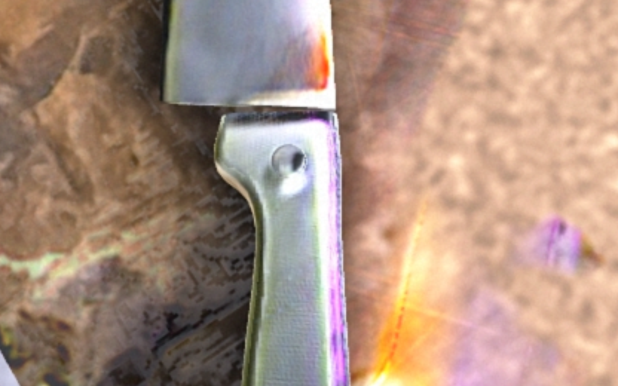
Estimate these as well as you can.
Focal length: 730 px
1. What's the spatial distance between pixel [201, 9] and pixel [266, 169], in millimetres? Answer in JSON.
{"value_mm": 36}
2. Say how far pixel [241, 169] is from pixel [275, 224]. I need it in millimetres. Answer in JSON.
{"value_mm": 11}
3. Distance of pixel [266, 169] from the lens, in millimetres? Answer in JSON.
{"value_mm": 123}
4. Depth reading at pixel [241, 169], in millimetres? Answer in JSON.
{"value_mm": 123}
